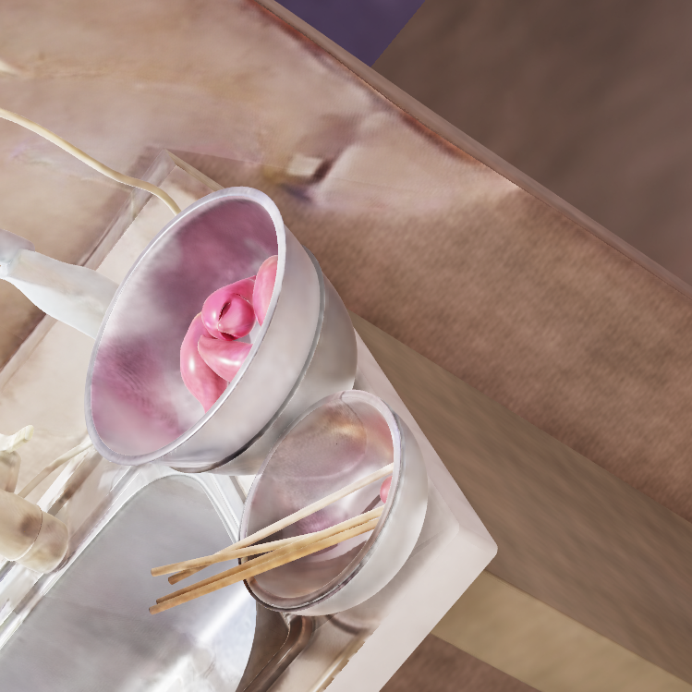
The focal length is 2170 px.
**From the camera's viewpoint, is the cream lever located at (1, 445) closer in than the chopstick located at (363, 519)?**
no

**From the camera's viewpoint, is the bowl located at (393, 554) closer in than the surface at (429, 300)?**
yes

**From the camera's viewpoint, is the surface at (346, 470) closer in than the surface at (443, 358)?**
yes

**How far is the surface at (27, 322) from me, looking through this camera, in meters? Round it.**
2.0

